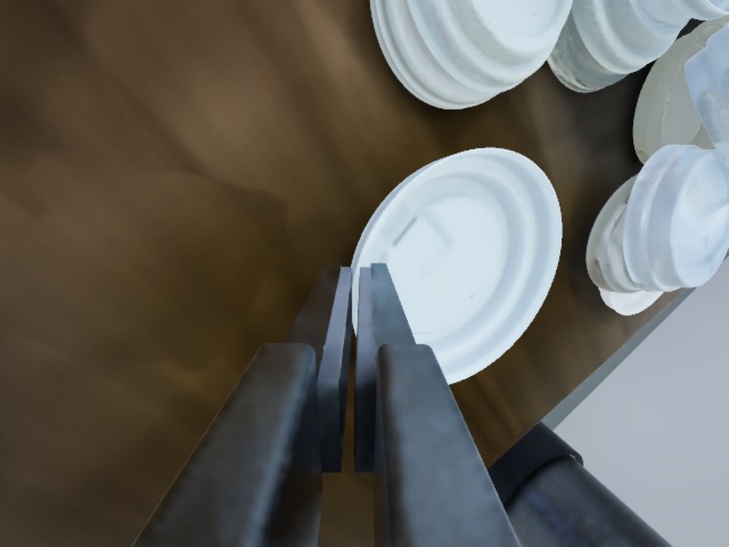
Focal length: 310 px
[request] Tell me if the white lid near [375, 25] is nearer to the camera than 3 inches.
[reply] No.
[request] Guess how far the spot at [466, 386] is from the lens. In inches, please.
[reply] Approx. 8.6 inches.
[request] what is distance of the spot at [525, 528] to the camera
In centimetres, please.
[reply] Approx. 39.8 centimetres.
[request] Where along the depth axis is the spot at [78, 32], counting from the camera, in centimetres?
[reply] Approx. 9.6 centimetres.
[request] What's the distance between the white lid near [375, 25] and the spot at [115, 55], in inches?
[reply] Approx. 3.6 inches.
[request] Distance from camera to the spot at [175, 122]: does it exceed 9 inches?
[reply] No.
